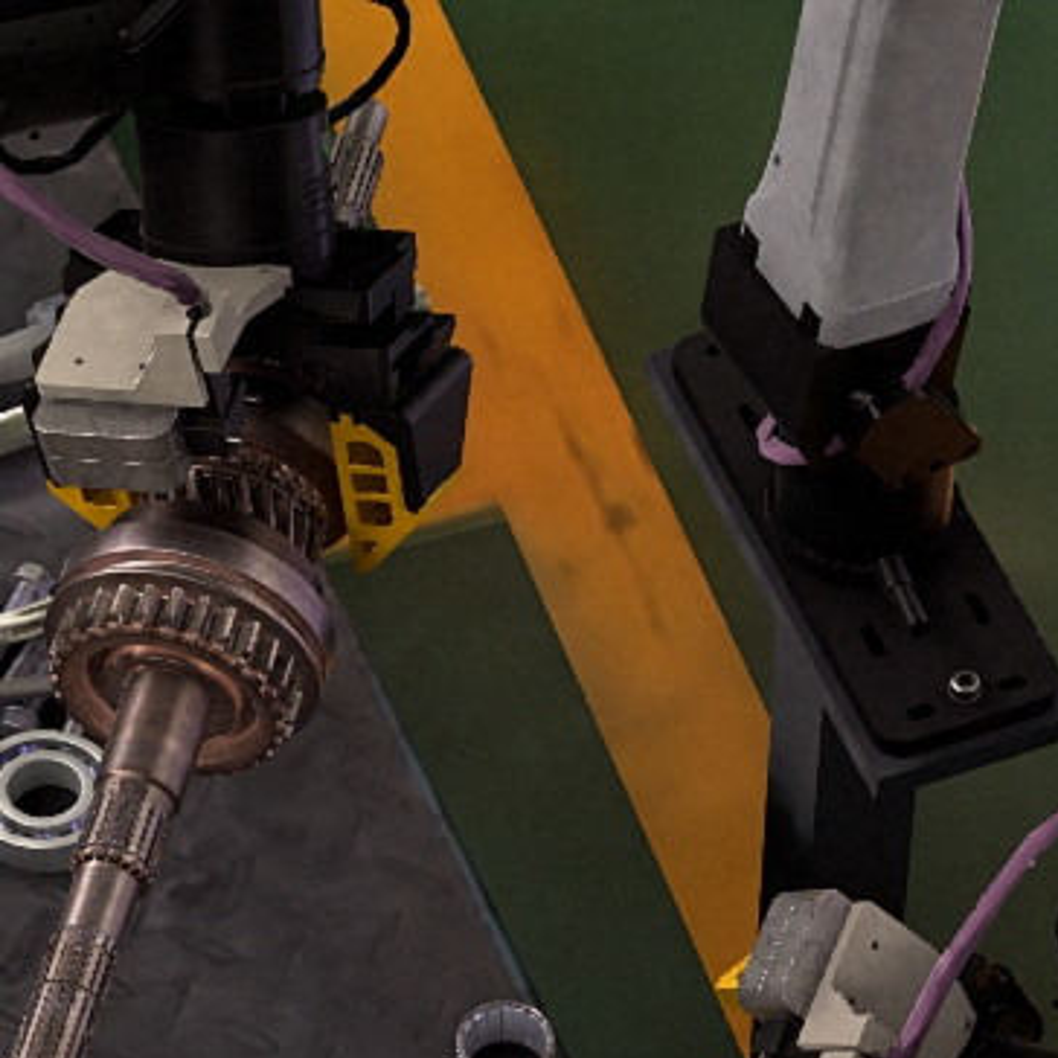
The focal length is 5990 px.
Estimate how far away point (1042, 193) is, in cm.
317.6
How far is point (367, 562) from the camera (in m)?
1.797
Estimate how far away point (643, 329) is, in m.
3.101
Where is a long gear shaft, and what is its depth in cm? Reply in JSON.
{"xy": [129, 855], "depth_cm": 170.4}
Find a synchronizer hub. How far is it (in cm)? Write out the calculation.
Location: (204, 568)
Endpoints: (55, 592), (327, 676)
Size in the image = √((327 − 55)² + (676 − 592)²) = 285 px
Physical size ≈ 8.3 cm
Depth = focal length × physical size / size in the image = 5990 × 8.3 / 285 = 174.4 cm
